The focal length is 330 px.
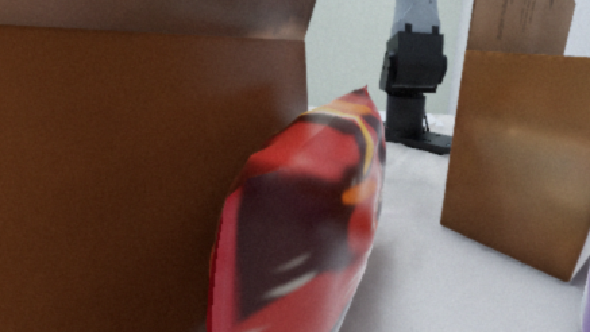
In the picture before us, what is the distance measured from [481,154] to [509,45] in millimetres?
101

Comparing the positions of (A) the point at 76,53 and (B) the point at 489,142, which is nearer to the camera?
(A) the point at 76,53

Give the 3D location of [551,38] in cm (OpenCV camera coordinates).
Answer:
(25.0, -12.5, 28.0)

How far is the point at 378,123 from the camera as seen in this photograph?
19.4 cm

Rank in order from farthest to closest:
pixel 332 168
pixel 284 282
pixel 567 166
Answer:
pixel 567 166 > pixel 332 168 > pixel 284 282

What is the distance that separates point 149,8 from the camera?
0.383 ft

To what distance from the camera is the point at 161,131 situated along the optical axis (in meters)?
0.125

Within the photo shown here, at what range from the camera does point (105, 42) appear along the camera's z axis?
0.107 metres

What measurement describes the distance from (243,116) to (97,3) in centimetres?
7.5

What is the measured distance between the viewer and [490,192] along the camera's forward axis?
8.34 inches

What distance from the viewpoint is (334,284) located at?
4.06 inches

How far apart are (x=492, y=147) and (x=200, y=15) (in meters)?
0.186

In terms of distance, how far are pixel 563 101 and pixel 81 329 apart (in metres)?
0.235

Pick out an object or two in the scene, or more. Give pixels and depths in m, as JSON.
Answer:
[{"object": "red snack packet", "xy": [311, 216], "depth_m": 0.085}, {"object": "brown cardboard box", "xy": [523, 151], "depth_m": 0.187}]

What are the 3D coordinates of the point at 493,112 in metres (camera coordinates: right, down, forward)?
(0.136, -0.037, 0.202)

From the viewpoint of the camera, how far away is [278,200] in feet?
0.256

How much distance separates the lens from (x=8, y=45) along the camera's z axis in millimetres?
88

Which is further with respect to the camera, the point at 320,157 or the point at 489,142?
the point at 489,142
